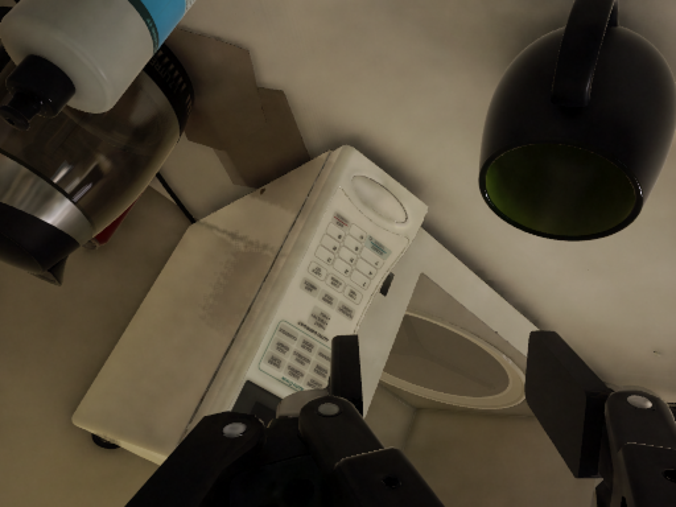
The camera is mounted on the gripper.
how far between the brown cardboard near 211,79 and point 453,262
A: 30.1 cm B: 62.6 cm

A

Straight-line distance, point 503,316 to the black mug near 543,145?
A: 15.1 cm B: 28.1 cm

B

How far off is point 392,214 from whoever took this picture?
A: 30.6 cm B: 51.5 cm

B

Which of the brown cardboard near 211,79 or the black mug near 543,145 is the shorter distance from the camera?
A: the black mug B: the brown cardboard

A

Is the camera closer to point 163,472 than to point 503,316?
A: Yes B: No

A

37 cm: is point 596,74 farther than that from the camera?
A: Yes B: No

B

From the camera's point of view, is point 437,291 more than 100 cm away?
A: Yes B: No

B

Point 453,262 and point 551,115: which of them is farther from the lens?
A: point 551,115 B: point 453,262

B

